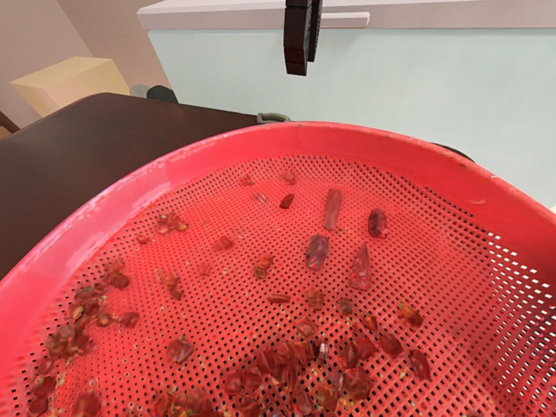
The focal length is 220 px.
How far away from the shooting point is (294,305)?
0.710 feet

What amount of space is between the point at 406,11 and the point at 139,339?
0.775 metres

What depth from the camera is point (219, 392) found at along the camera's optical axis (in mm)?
180

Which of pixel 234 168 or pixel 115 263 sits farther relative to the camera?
pixel 234 168

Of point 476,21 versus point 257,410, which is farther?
point 476,21

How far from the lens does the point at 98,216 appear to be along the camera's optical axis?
0.839 feet

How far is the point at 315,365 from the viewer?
185mm

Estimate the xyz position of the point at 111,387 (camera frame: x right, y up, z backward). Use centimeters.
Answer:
(-14.4, -15.4, -19.1)

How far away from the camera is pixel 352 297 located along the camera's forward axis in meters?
0.216

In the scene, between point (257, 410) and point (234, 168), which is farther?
point (234, 168)

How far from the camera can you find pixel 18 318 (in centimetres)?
20.0

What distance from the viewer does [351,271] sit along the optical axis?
0.739 feet

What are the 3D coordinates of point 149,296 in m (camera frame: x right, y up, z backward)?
(-0.138, -0.095, -0.239)

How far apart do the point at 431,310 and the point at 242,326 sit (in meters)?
0.175

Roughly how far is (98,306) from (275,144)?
29.2 cm

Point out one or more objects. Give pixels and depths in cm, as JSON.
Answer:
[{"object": "red perforated tray", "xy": [397, 155], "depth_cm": 28.6}, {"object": "red chili pepper", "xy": [364, 280], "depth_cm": 21.7}]

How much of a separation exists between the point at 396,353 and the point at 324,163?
0.798 feet

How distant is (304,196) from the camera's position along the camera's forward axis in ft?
1.010
